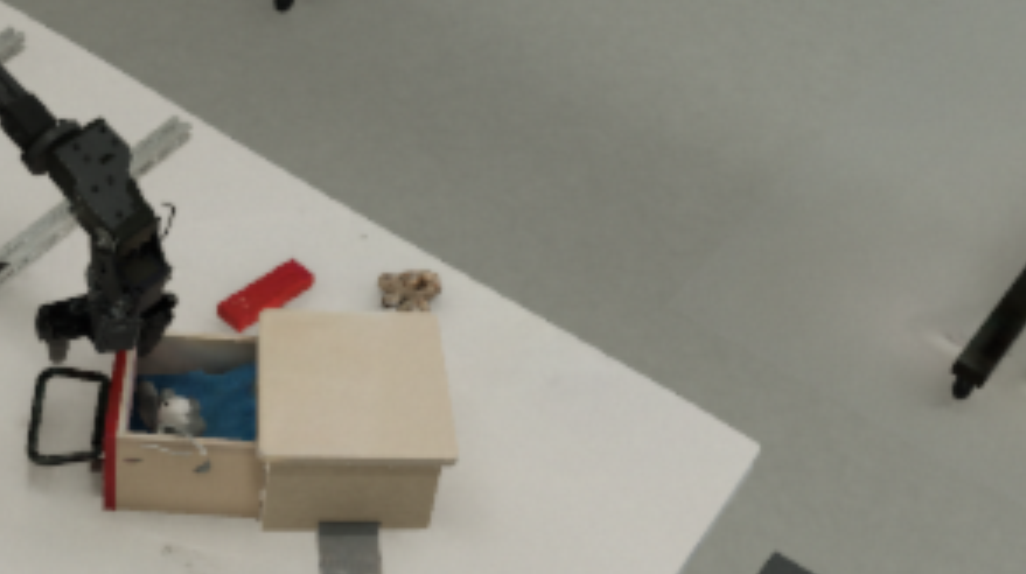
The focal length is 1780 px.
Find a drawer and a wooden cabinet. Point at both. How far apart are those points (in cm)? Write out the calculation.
Drawer: at (148, 484), depth: about 136.9 cm
Wooden cabinet: at (358, 435), depth: about 134.1 cm
Offset across the image: about 16.8 cm
Depth offset = 136.9 - 134.1 = 2.8 cm
Straight-line distance = sqrt(offset across the image^2 + depth offset^2) = sqrt(16.8^2 + 2.8^2) = 17.0 cm
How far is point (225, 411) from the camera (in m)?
1.409
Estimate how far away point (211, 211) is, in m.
1.649
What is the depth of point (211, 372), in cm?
144.1
